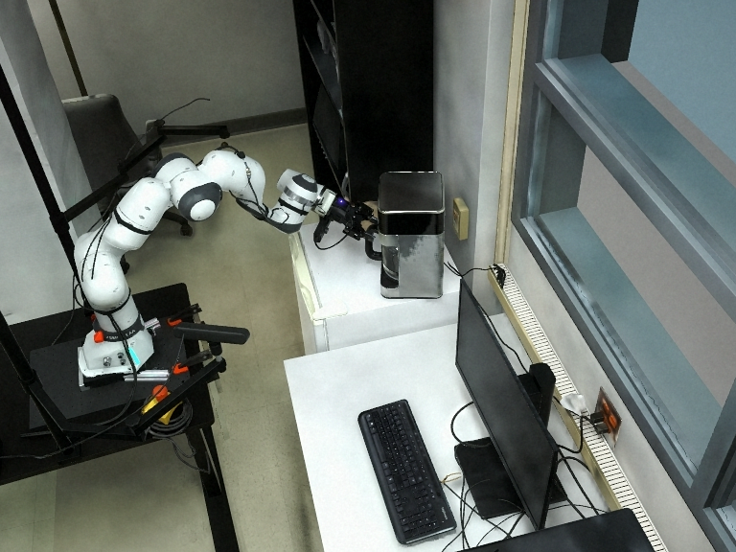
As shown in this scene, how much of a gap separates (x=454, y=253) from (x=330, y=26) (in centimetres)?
89.3

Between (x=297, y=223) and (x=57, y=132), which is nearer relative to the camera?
(x=297, y=223)

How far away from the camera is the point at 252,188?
7.089 feet

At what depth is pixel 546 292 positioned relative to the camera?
233.4cm

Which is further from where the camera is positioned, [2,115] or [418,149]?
[418,149]

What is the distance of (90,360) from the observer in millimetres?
2299

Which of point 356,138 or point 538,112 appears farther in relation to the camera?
point 356,138

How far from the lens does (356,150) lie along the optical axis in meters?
2.72

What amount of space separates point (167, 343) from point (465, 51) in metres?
1.25

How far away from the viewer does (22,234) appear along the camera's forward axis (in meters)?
2.56

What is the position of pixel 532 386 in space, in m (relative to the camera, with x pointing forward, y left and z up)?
(1.956, -0.408, -0.274)

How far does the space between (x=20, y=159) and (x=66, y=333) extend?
0.55 m

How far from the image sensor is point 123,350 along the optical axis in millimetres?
2286

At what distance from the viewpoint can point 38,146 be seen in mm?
2371

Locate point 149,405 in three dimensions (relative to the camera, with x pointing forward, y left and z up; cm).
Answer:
(220.9, 60.5, -36.1)

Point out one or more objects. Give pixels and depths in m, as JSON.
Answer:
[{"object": "computer monitor", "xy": [532, 463], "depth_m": 1.813}, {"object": "black keyboard", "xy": [417, 473], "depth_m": 2.195}, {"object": "white boxy cabinet", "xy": [314, 329], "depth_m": 2.537}, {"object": "coffee maker", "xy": [424, 210], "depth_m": 2.304}]

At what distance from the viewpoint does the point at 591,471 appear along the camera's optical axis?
209.0 centimetres

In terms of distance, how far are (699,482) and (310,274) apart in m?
1.42
